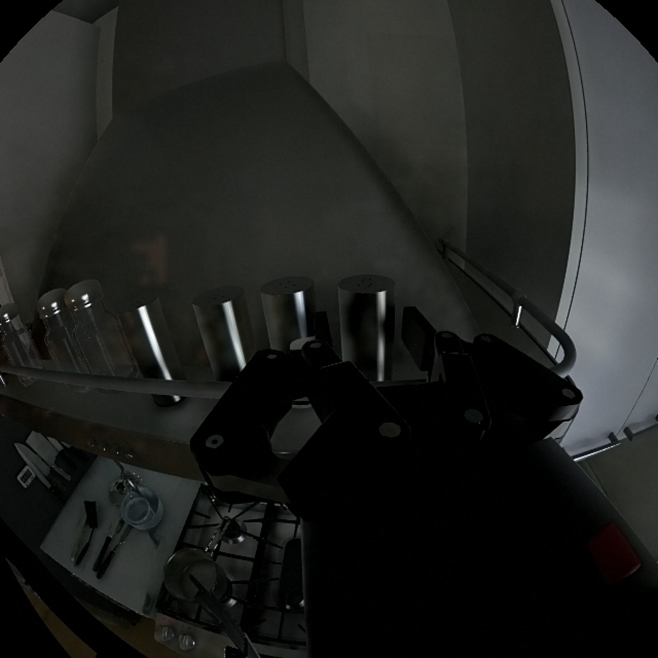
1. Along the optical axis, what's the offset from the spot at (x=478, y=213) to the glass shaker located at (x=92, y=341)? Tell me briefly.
-28.4 cm.
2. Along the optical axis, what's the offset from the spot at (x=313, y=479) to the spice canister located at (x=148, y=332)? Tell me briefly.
10.2 cm.
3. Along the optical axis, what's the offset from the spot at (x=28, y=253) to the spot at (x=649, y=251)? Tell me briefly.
-13.7 cm.
